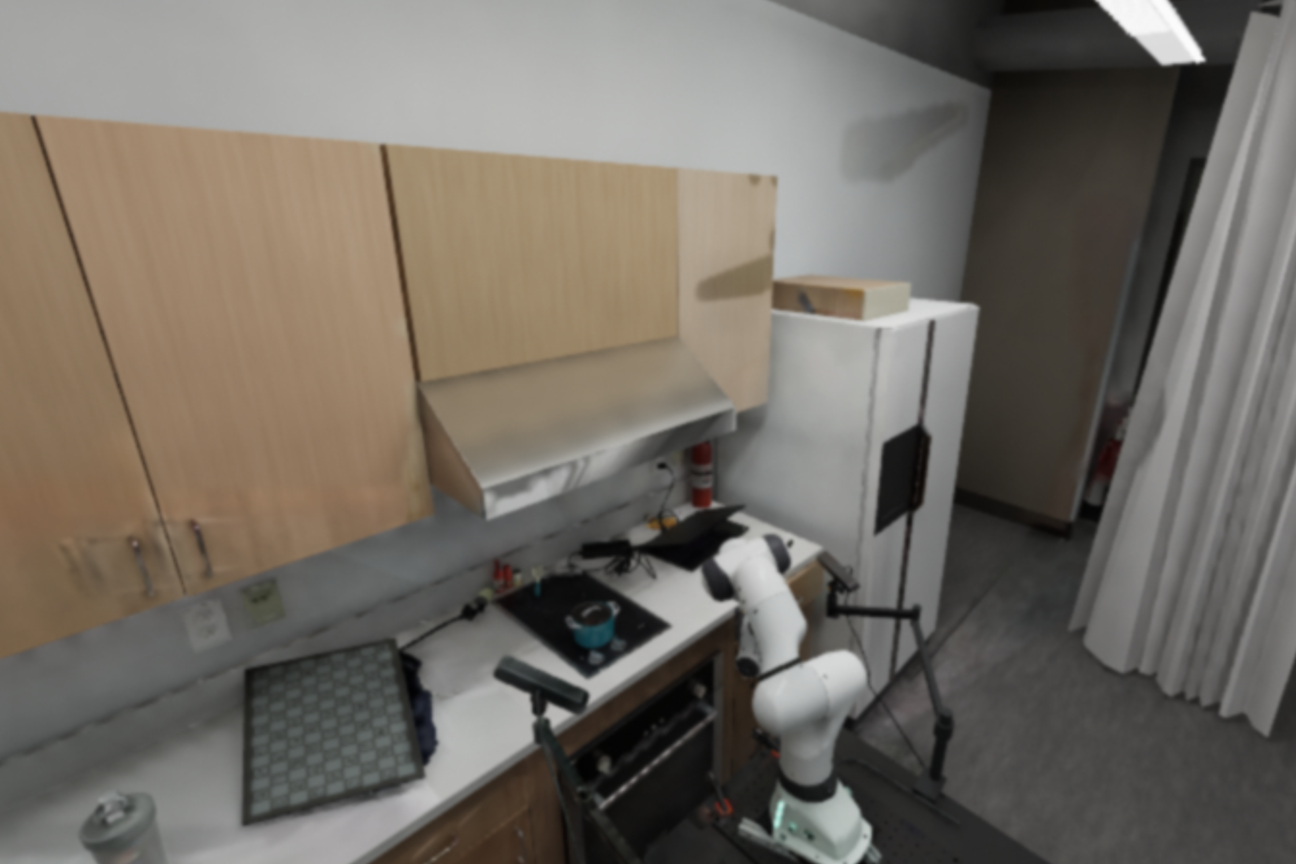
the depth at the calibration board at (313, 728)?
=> 139 centimeters
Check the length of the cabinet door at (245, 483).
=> 76 centimeters
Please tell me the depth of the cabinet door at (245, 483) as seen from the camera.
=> 113 centimeters
